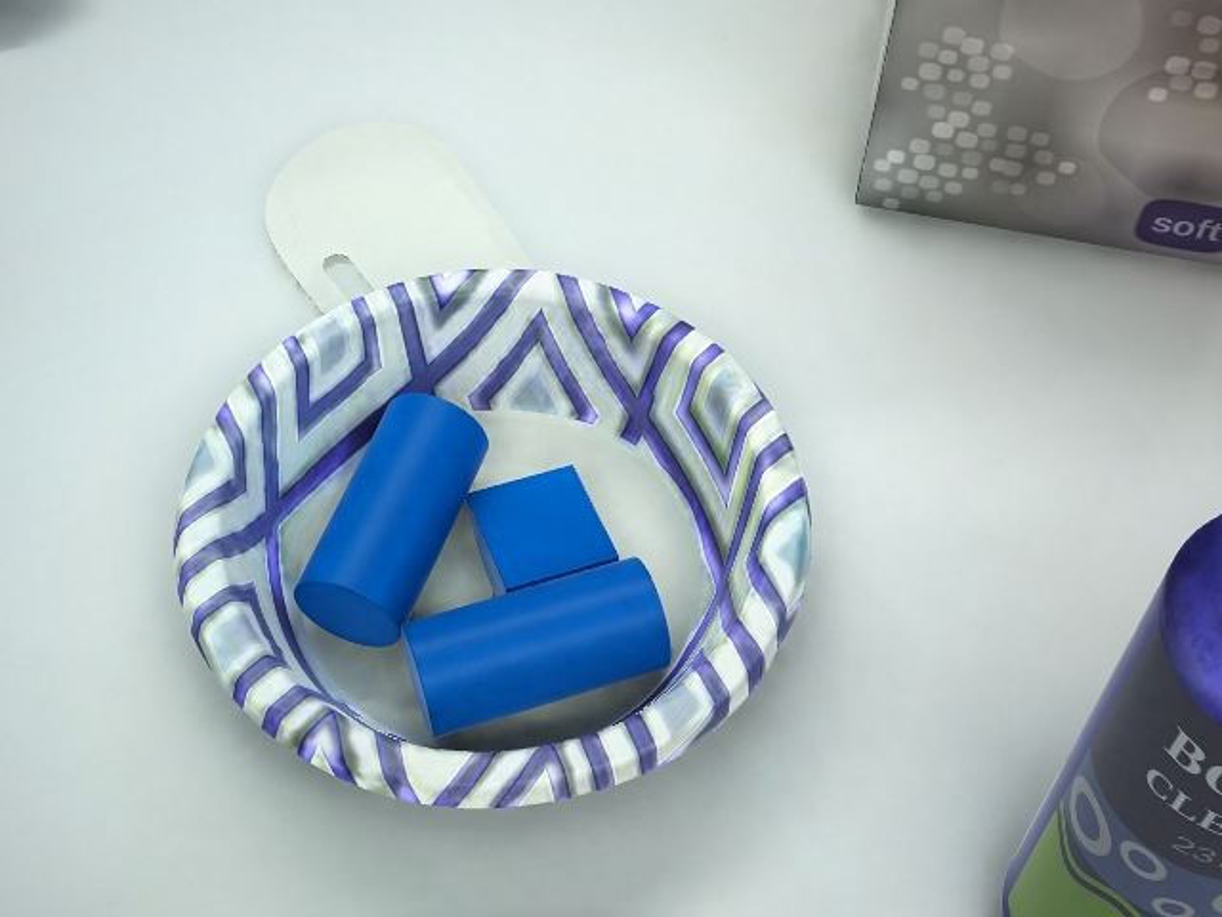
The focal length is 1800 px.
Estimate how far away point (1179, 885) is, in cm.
34.1
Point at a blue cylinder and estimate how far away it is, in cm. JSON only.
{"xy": [365, 575], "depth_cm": 42.9}
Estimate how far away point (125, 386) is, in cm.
49.9
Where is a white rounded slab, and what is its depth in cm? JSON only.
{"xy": [419, 228], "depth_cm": 53.5}
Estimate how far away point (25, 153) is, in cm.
54.9
